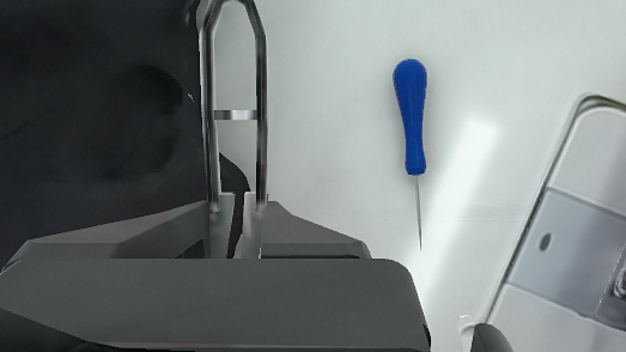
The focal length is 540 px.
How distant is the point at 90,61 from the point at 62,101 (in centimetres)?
2.6

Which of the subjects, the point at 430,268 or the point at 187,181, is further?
the point at 430,268

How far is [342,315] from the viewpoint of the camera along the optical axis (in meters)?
0.079

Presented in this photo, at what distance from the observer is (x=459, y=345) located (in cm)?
33.8

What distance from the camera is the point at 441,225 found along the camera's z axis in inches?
13.47

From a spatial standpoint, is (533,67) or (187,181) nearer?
(187,181)

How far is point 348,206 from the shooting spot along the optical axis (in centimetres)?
34.9

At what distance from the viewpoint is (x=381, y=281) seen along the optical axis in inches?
3.37

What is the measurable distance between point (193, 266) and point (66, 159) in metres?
0.222

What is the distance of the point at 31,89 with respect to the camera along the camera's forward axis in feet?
0.915

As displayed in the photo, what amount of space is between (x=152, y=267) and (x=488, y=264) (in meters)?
0.286

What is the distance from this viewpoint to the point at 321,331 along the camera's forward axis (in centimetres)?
7.7

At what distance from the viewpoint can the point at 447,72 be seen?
0.345 metres

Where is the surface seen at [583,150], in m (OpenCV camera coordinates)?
(0.164, -0.016, 0.333)

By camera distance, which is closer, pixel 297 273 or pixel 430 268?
pixel 297 273

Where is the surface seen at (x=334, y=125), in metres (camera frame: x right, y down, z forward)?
(0.014, -0.033, 0.352)

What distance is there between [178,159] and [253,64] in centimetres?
10.1
